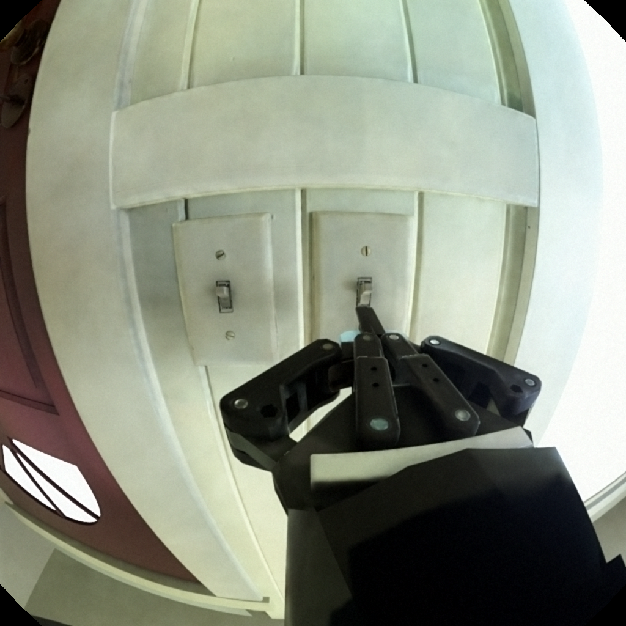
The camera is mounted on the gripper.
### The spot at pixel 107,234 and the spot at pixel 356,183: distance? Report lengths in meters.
My estimate is 0.177 m.

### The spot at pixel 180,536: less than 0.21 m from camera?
no

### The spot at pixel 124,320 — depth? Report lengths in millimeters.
186 mm, roughly.

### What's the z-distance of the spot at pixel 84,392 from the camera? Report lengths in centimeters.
The camera is 20.9 cm from the spot at pixel 84,392.

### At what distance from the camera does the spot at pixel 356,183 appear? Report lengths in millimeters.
162 mm or so.

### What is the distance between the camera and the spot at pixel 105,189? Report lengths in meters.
The camera is 0.153 m from the spot at pixel 105,189.

